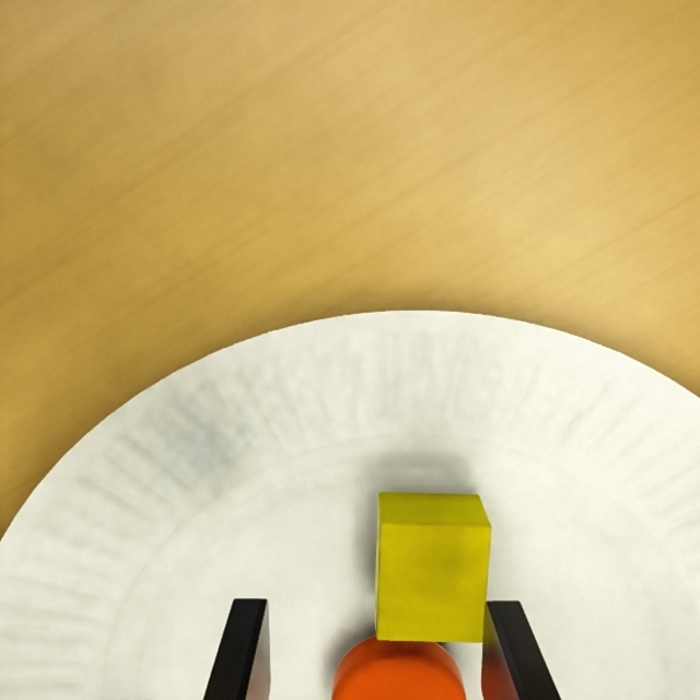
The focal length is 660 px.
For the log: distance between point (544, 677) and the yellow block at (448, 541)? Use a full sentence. The segment joining point (544, 677) and the yellow block at (448, 541) has a length of 47 millimeters.
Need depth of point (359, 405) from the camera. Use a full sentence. As far as I can tell, point (359, 405) is 154 millimeters from the camera.
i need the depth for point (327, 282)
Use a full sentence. Measured from the camera, point (327, 282) is 160 millimeters away.
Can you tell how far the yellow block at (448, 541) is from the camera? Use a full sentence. The yellow block at (448, 541) is at a depth of 154 millimeters.
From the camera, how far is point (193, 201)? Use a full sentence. The depth at point (193, 201) is 157 millimeters.
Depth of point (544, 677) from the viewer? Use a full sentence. In this image, the depth of point (544, 677) is roughly 108 millimeters.
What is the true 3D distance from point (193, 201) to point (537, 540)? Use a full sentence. The estimated distance from point (537, 540) to point (193, 201) is 123 millimeters.
